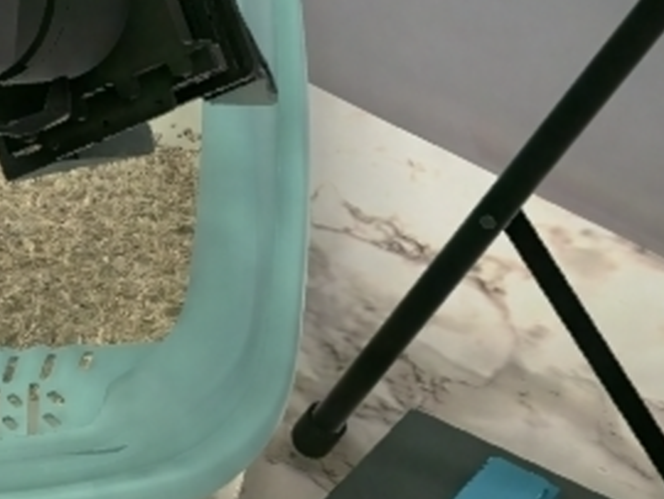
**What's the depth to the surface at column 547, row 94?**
About 91.4 cm from the camera.

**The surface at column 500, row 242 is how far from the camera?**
Roughly 89.3 cm.

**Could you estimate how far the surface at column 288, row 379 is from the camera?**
Its depth is about 66.4 cm.

